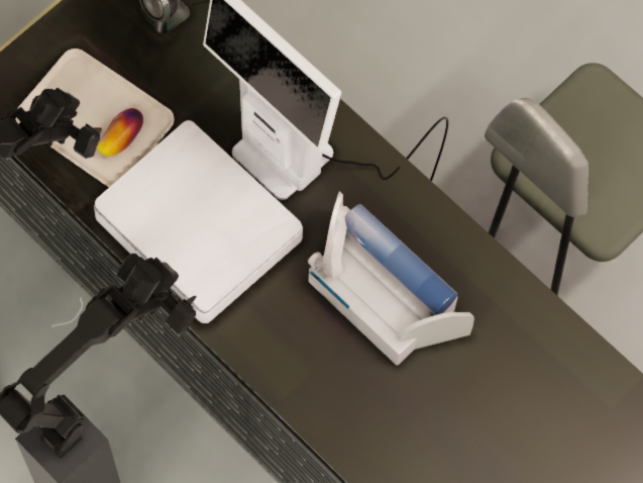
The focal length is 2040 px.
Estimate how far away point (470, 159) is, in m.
5.510
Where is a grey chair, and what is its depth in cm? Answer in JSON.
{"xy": [605, 177], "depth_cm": 500.0}
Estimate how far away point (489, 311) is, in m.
4.485
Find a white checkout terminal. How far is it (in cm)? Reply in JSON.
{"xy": [281, 103], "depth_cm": 418.0}
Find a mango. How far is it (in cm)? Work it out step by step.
Position in the image: (121, 125)
Opposite edges: (106, 155), (137, 109)
Apparent size = √((137 − 106)² + (155 − 109)²) = 55 px
Physical size ≈ 12.9 cm
Distance from the camera = focal length × physical size / apparent size = 2040 × 12.9 / 55 = 478.5 cm
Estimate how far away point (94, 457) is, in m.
4.345
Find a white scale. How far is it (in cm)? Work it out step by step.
Position in the image: (224, 220)
Opposite edges: (139, 161), (257, 279)
Apparent size = √((257 − 139)² + (279 − 161)²) = 167 px
Physical size ≈ 37.5 cm
Distance from the camera = focal length × physical size / apparent size = 2040 × 37.5 / 167 = 458.1 cm
